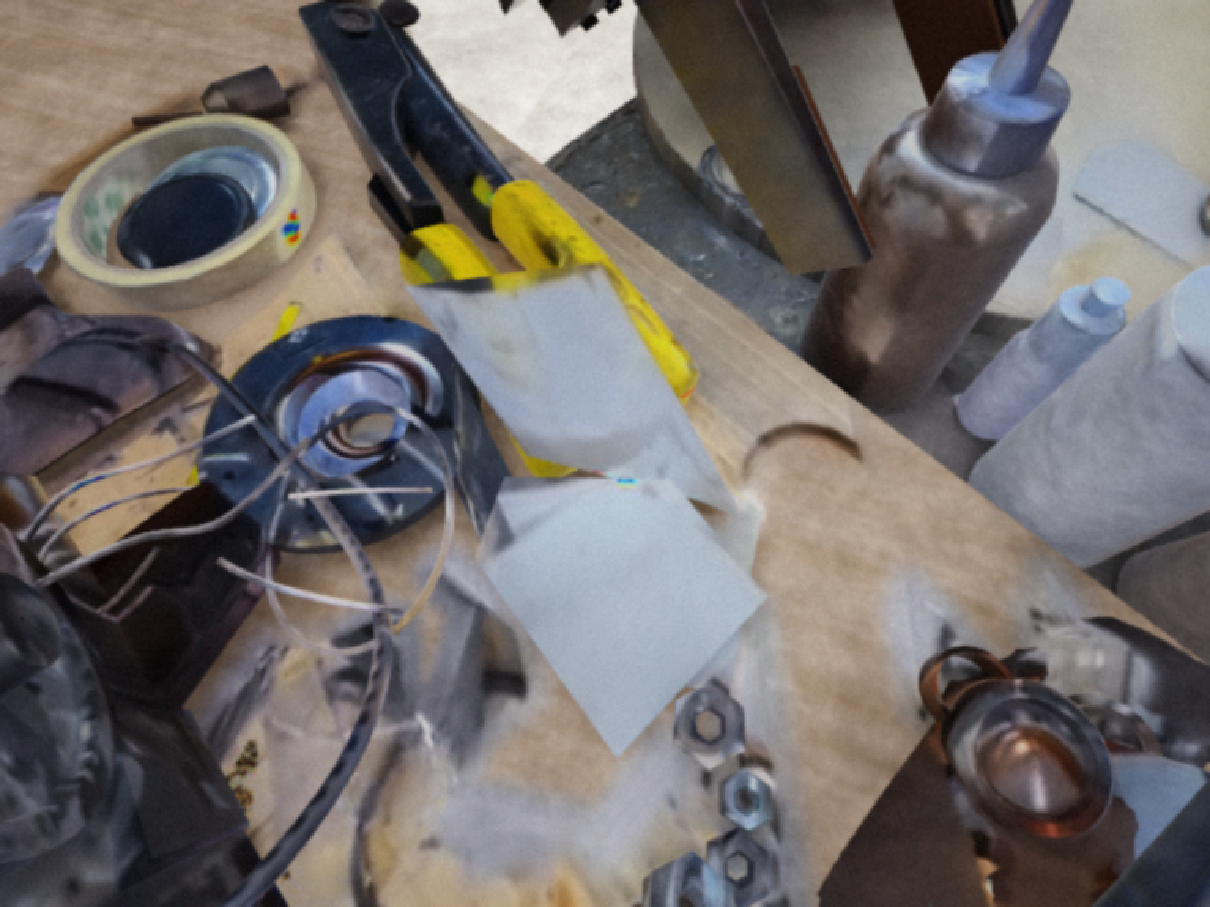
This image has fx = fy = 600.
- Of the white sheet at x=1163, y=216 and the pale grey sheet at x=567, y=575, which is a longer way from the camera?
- The white sheet.
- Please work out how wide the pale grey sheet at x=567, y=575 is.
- 7.0 centimeters.
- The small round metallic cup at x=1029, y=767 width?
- 3.4 centimeters.
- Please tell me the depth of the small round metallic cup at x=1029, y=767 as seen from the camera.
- 14.4 centimeters.
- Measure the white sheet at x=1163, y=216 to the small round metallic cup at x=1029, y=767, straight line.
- 23.8 centimeters.
